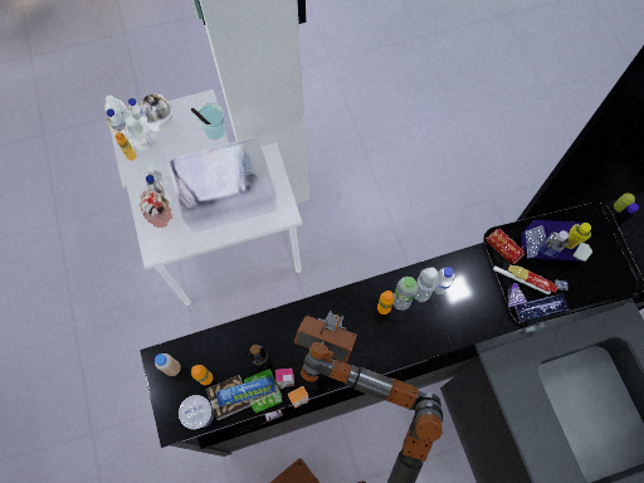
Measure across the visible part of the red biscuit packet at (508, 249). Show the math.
Real span: about 12.3 cm
Endpoints: (491, 233), (519, 259)
Span in the image = sqrt((519 - 491)^2 + (259 - 233)^2) = 38 px
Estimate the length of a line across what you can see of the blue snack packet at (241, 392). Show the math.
Real span: about 17.7 cm
Endpoints: (217, 399), (274, 383)
Span in the image = sqrt((274 - 217)^2 + (399 - 383)^2) = 59 px
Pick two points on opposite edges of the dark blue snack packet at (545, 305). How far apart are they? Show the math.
Real span: about 16.9 cm
Endpoints: (517, 313), (565, 301)
Span in the image = sqrt((565 - 517)^2 + (313 - 301)^2) = 49 px
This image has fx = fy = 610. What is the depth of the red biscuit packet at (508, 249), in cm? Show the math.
Distance = focal length * real span / span in the image = 610 * 12.3 / 38 = 197.4 cm
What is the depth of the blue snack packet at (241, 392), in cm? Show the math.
Distance = focal length * real span / span in the image = 610 * 17.7 / 59 = 183.0 cm
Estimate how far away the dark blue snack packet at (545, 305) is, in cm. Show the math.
Distance = focal length * real span / span in the image = 610 * 16.9 / 49 = 210.4 cm
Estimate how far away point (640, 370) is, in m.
2.23
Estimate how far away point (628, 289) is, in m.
2.04
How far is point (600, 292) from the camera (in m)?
2.04
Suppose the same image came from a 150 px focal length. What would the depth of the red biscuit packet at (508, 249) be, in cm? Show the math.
Distance = focal length * real span / span in the image = 150 * 12.3 / 38 = 48.6 cm
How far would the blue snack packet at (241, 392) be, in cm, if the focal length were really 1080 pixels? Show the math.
Distance = focal length * real span / span in the image = 1080 * 17.7 / 59 = 324.0 cm
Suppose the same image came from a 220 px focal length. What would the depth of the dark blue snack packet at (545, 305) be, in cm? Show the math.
Distance = focal length * real span / span in the image = 220 * 16.9 / 49 = 75.9 cm
